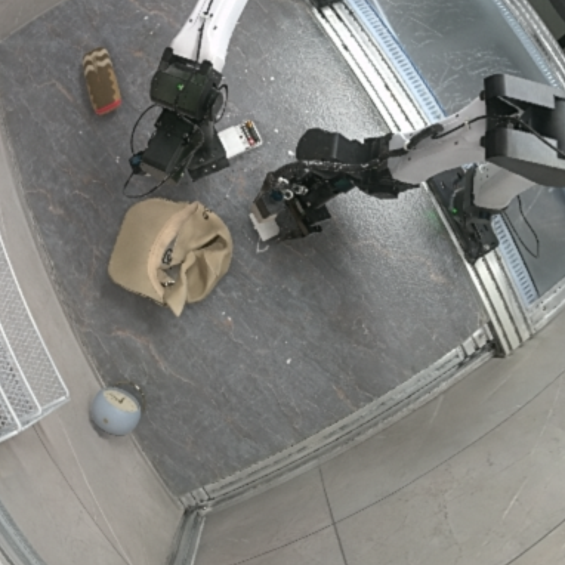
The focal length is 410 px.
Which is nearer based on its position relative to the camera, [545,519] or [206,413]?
[545,519]

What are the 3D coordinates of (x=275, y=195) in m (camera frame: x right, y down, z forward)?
(-0.010, -0.121, 0.561)

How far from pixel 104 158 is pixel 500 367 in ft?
2.913

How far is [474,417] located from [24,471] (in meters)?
0.697

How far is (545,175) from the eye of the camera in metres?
0.347

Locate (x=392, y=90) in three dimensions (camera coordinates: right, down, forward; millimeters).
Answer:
(223, -384, 737)

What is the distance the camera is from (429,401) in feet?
2.566

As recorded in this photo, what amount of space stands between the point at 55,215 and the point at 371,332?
650 millimetres

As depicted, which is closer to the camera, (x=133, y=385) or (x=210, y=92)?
(x=210, y=92)

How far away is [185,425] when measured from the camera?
0.723 m

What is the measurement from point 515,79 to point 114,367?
2.513 ft

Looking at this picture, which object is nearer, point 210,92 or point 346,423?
point 210,92

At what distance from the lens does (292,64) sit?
0.728m

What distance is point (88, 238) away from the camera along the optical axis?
71.3 cm

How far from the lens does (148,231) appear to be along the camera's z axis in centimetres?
69.8

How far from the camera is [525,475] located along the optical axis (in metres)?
0.424

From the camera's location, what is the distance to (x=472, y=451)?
21.53 inches
